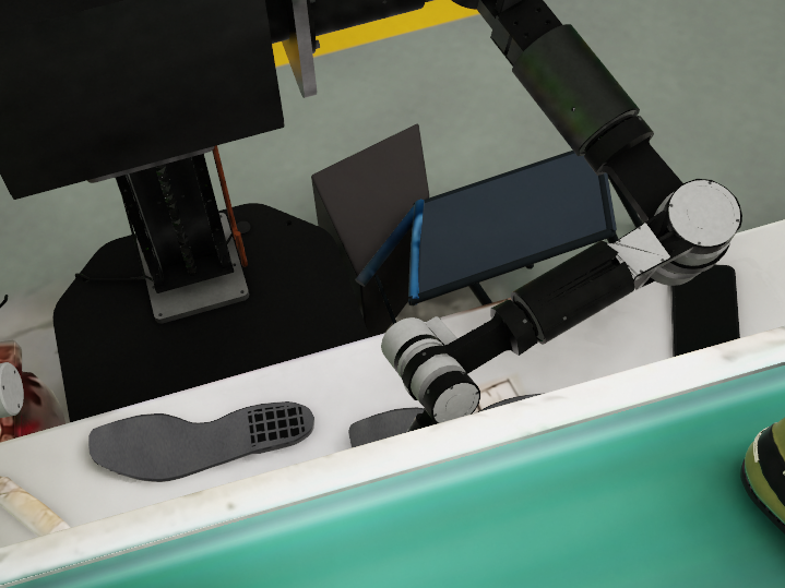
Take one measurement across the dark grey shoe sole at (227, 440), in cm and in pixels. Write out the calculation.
Real size: about 26.5 cm
Endpoints: (89, 453), (311, 433)
Apparent size = sqrt((311 - 89)^2 + (453 - 433)^2) = 223 px
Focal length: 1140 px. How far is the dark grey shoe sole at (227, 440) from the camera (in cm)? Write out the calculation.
Distance = focal length * real size / apparent size = 1140 * 26.5 / 223 = 135.5 cm
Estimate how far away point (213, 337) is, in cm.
196.3
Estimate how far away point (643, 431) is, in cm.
100.0
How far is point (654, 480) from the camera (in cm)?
97.4
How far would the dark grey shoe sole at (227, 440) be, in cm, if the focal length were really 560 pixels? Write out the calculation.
Distance = focal length * real size / apparent size = 560 * 26.5 / 223 = 66.5 cm
